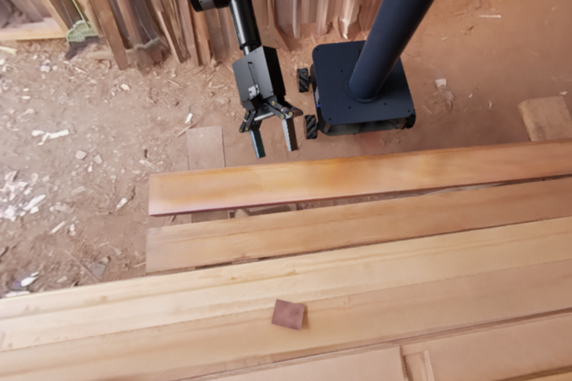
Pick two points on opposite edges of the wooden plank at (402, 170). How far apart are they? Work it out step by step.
True size ≈ 10.6 cm
Edges: (401, 152), (404, 192)
Size in pixels = √((404 - 401)² + (192 - 152)²) = 40 px
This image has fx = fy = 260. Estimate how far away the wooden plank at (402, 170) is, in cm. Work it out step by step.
Depth = focal length · true size / size in pixels = 260 · 10.6 / 40 = 68.9 cm
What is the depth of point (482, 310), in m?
0.590
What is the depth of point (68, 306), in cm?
54.1
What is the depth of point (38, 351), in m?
0.518
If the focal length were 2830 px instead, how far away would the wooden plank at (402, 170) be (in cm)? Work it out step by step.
Depth = focal length · true size / size in pixels = 2830 · 10.6 / 40 = 750.0 cm
